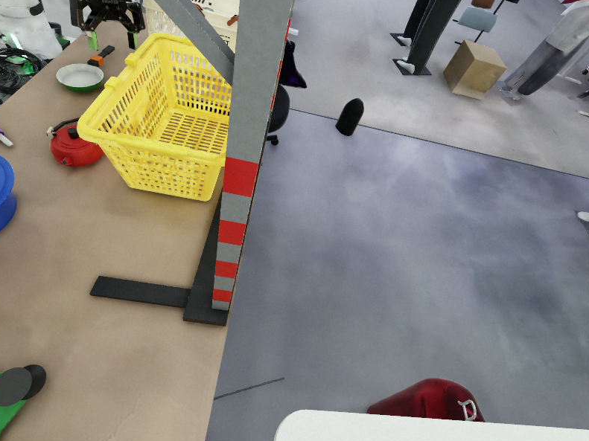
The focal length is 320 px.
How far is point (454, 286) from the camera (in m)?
1.790
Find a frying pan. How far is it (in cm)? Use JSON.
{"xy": [69, 75], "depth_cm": 84.0}
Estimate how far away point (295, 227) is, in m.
1.767
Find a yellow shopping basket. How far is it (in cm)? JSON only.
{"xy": [155, 43], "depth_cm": 72.9}
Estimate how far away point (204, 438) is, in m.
0.461
